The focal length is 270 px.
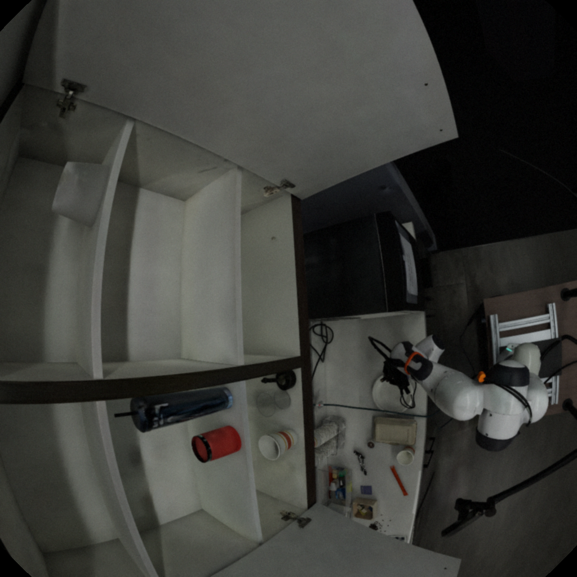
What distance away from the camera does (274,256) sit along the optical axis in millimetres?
935

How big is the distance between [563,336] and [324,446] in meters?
1.307

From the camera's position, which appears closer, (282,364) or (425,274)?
(282,364)

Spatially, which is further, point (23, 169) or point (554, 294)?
point (554, 294)

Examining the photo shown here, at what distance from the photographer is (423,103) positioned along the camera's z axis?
0.489m

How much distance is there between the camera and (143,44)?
279 mm

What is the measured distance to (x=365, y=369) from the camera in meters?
1.348

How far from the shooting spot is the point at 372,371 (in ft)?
4.340

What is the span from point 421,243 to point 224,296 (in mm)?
1360

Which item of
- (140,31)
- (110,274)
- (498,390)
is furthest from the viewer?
(110,274)

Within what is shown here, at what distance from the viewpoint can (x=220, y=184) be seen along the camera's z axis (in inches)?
30.04

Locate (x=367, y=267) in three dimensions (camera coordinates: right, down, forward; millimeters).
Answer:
(288, -77, 936)

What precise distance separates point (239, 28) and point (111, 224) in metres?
0.646

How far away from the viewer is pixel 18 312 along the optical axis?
42.8 cm

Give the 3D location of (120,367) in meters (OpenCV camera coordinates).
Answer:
(-0.409, 0.191, 0.539)

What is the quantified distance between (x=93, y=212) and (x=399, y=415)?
4.884ft

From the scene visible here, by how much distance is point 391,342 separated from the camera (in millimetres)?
1277
